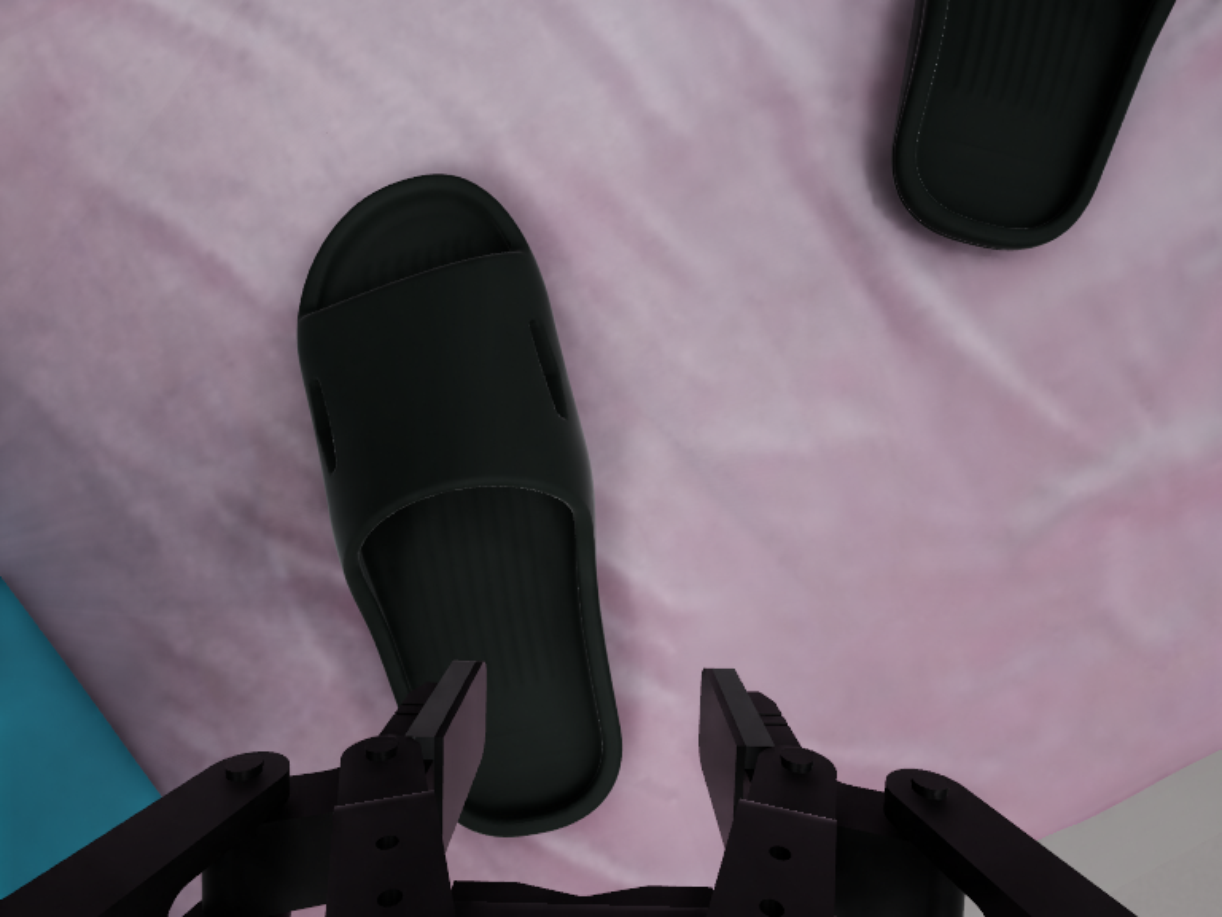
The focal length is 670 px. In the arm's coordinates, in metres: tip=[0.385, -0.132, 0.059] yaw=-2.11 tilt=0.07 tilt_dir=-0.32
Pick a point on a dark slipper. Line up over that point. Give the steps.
Dark slipper: at (408, 411)
Going straight down, the gripper lands at: (604, 581)
Offset right in the picture ≈ -0.070 m
Offset up in the picture ≈ 0.069 m
Picture right, in the arm's axes = (cos(yaw), sin(yaw)) = (cos(-2.11), sin(-2.11)) = (-0.513, -0.858)
Picture up, in the arm's axes = (-sin(yaw), cos(yaw)) = (0.858, -0.513)
Move = offset right × picture right + offset up × picture up = -0.070 × (-0.513, -0.858) + 0.069 × (0.858, -0.513) = (0.095, 0.025) m
New position = tip + move = (0.385, -0.132) + (0.095, 0.025) = (0.480, -0.107) m
Length of the move = √(0.095² + 0.025²) = 0.098 m
Lined up already (within 0.02 m)? 0.098 ≥ 0.02, so no
